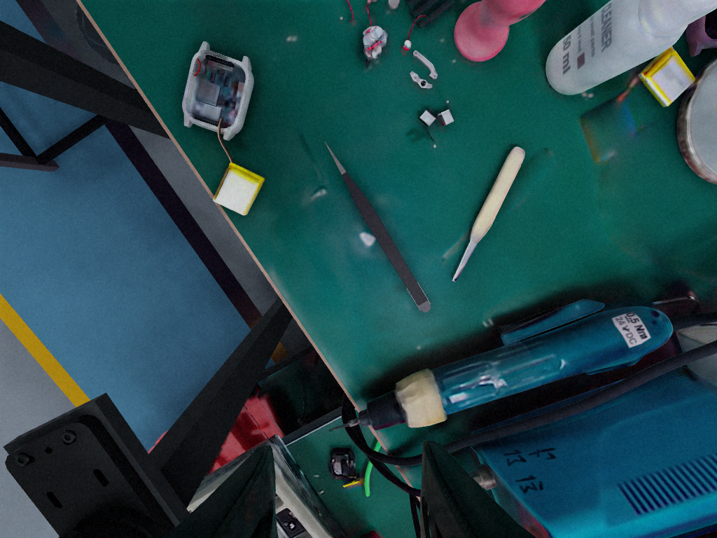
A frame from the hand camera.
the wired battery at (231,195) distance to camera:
23.4 cm.
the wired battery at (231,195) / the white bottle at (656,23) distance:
23.5 cm.
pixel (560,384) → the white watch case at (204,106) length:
31.5 cm.
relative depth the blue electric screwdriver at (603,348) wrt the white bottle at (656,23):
7.1 cm.
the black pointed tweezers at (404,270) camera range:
24.5 cm.
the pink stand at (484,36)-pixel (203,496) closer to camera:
The pink stand at (484,36).
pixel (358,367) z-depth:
26.3 cm.
